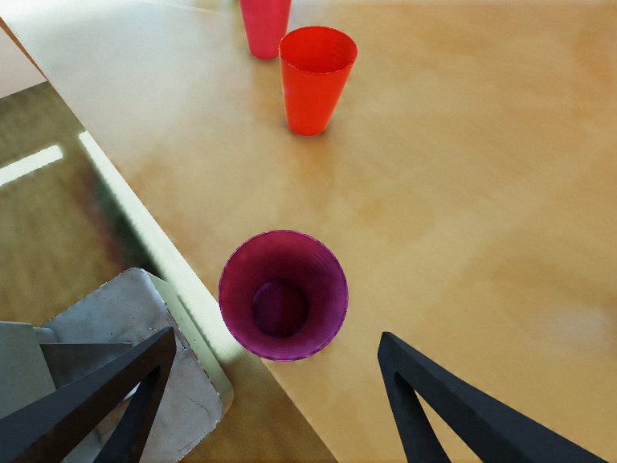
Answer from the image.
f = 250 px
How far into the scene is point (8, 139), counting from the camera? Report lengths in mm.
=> 1043
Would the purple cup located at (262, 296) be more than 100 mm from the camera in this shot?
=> Yes
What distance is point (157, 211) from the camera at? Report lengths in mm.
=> 242
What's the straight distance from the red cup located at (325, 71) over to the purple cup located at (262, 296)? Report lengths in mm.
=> 263
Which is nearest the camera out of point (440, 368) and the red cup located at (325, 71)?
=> point (440, 368)
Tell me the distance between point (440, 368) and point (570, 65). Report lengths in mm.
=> 564
